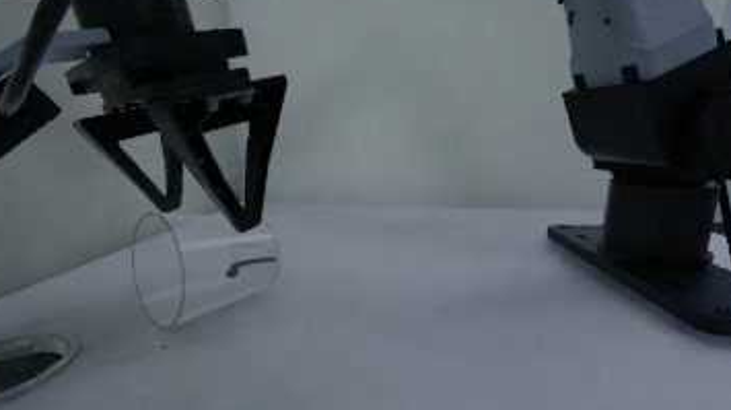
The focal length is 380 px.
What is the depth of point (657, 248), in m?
0.27
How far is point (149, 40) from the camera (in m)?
0.17
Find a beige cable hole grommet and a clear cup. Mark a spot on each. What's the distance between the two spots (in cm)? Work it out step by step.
Beige cable hole grommet: pixel (11, 345), depth ≈ 22.2 cm
Clear cup: pixel (169, 268), depth ≈ 27.0 cm
Offset across the image ≈ 8.1 cm
Depth offset = 27.0 - 22.2 = 4.8 cm
Total distance = sqrt(offset across the image^2 + depth offset^2) = sqrt(8.1^2 + 4.8^2) = 9.4 cm
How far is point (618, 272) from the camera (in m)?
0.28
